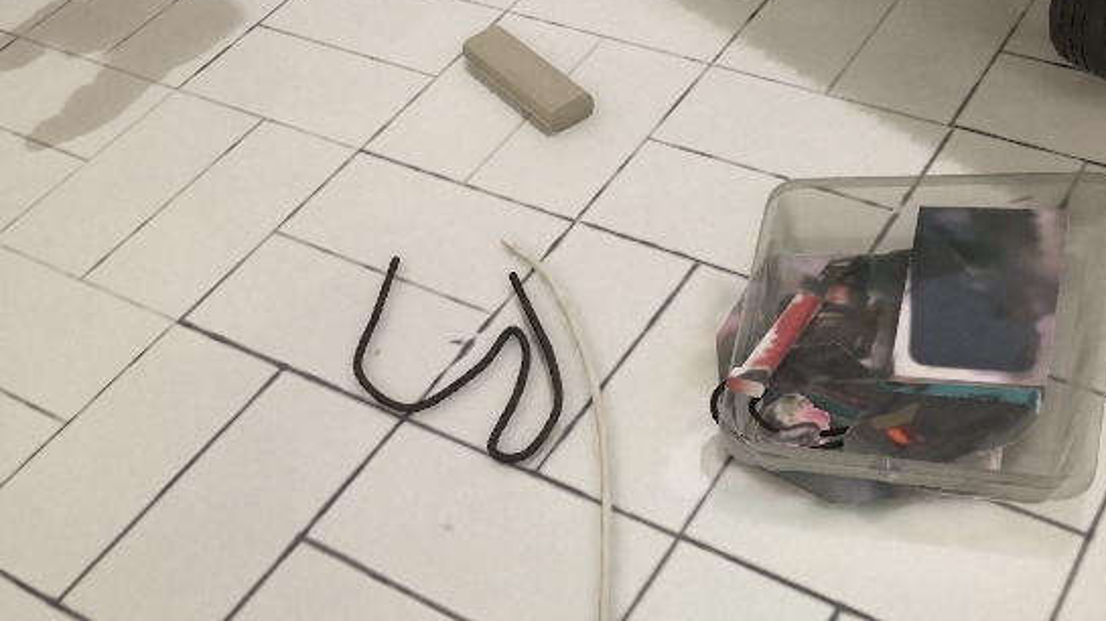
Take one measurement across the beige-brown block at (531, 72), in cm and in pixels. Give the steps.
Real size: about 4.0 cm
Opposite edges: (512, 97), (543, 58)
Size in pixels = sqrt((543 - 512)^2 + (97 - 58)^2) = 50 px
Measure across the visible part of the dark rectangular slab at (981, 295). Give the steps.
Real size: about 9.1 cm
Opposite edges: (905, 285), (1056, 305)
Size in pixels = sqrt((1056 - 905)^2 + (305 - 285)^2) = 152 px
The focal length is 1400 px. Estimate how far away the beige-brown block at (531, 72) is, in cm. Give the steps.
Depth = focal length * real size / size in pixels = 1400 * 4.0 / 50 = 112.0 cm
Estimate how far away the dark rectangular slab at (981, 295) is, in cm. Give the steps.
Depth = focal length * real size / size in pixels = 1400 * 9.1 / 152 = 83.8 cm
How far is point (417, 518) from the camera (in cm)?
82.6
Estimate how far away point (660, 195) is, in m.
1.007
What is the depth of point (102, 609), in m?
0.804
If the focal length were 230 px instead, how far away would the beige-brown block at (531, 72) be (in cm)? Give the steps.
Depth = focal length * real size / size in pixels = 230 * 4.0 / 50 = 18.4 cm
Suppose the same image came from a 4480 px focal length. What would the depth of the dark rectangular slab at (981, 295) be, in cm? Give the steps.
Depth = focal length * real size / size in pixels = 4480 * 9.1 / 152 = 268.2 cm
